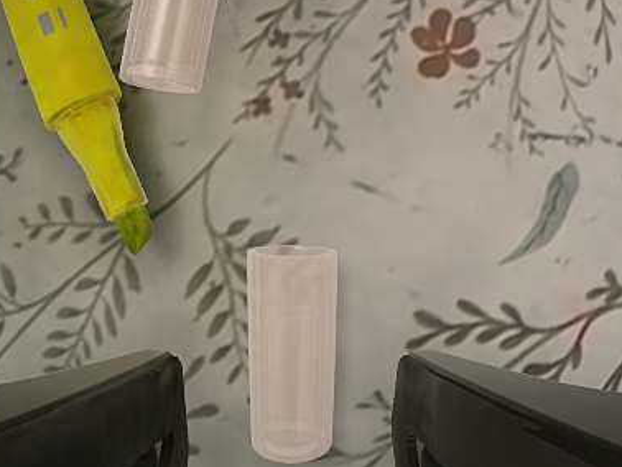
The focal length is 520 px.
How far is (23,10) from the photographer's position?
7.5cm

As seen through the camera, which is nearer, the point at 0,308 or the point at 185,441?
the point at 185,441

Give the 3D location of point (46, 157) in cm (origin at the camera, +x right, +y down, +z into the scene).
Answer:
(-5.2, -1.4, 9.3)

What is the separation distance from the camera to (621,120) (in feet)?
0.31

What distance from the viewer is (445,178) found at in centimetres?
9.5

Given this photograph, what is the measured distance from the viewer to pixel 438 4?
92mm

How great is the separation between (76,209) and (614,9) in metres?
0.12

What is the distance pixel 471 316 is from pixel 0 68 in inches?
4.27

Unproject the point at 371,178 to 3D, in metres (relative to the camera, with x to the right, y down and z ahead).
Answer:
(0.011, -0.010, 0.095)

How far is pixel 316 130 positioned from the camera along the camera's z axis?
0.09m

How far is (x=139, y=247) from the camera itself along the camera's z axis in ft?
0.28

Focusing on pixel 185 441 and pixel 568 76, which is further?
pixel 568 76

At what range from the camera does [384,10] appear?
0.302 ft

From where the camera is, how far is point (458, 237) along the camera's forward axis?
0.317 ft

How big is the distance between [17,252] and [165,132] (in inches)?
1.59

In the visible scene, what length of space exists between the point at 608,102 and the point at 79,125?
103mm

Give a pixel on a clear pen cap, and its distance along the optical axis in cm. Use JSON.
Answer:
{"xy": [150, 50], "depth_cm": 7.6}

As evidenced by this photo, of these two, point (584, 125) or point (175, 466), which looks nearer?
point (175, 466)
